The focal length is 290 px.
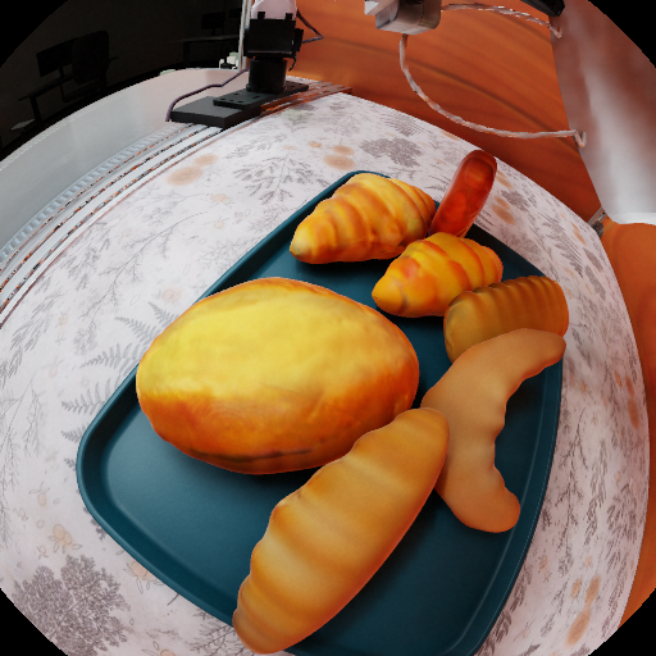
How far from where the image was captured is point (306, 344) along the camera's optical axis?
12.3 cm

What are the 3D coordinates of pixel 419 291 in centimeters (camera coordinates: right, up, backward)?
(5.7, 2.3, -17.2)

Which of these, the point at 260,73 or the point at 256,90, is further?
the point at 256,90

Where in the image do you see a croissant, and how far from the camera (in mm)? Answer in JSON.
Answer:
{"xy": [347, 221], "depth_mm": 184}

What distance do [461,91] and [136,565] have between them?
2.831 ft

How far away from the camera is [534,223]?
1.157ft

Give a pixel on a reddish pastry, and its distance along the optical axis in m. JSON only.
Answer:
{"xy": [477, 190], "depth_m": 0.158}

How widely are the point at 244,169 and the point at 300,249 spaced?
0.165 m

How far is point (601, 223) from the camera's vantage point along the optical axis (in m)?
0.485

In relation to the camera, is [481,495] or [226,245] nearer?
[481,495]

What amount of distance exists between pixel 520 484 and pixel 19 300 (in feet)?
1.405

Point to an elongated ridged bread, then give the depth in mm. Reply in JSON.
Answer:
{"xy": [331, 566], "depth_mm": 68}

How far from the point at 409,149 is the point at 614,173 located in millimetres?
328

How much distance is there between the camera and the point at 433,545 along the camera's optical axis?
0.414ft

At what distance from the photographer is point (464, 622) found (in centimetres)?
9.7

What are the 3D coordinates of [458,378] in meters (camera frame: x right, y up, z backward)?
(0.066, -0.026, -0.135)

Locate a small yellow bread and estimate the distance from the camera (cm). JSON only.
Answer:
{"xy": [454, 269], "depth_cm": 17.4}

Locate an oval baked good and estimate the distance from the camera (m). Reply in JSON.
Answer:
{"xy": [270, 359], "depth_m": 0.117}

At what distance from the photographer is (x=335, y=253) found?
19.0cm

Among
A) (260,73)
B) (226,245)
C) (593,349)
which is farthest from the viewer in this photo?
(260,73)

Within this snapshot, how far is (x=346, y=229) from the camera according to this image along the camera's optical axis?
7.30 inches

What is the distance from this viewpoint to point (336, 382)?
120mm

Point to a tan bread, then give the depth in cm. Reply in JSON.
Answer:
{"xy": [463, 404], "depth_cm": 13.0}
